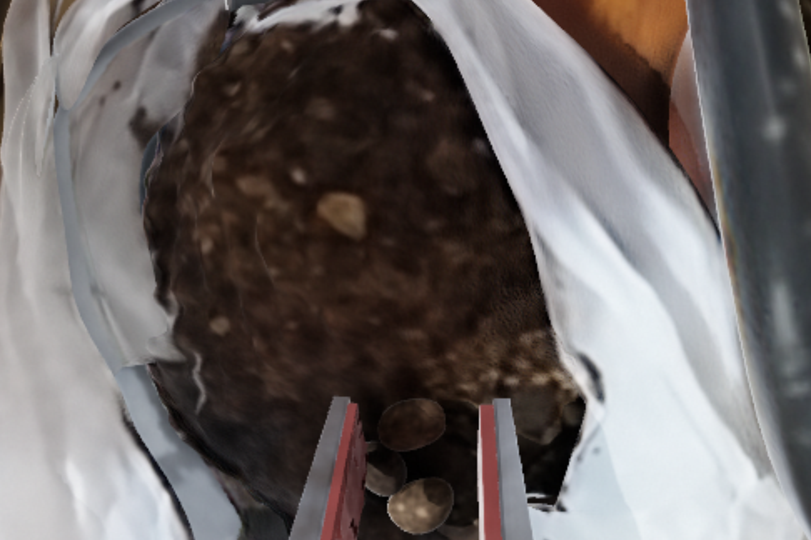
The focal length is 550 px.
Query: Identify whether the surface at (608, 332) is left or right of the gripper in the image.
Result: Looks like right.
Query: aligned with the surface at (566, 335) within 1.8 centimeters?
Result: No
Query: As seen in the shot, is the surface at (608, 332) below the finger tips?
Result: No.
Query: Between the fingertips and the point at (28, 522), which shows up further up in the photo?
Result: The fingertips are further up in the photo.
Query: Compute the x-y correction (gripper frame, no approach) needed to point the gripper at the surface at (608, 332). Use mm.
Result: It's 42 millimeters right and 22 millimeters up in the gripper's frame.
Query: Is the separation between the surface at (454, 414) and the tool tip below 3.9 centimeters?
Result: Yes
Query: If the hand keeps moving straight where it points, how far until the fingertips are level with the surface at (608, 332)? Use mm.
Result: I'd say 10 millimeters.
